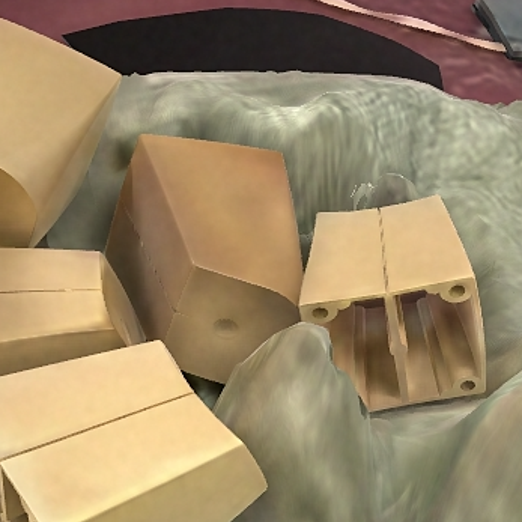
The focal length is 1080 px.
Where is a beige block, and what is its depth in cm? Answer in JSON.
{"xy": [100, 443], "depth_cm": 27.6}
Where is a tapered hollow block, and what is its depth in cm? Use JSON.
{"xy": [373, 282], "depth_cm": 33.8}
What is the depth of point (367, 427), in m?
0.32
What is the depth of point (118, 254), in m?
0.38
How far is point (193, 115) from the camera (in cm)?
39.4
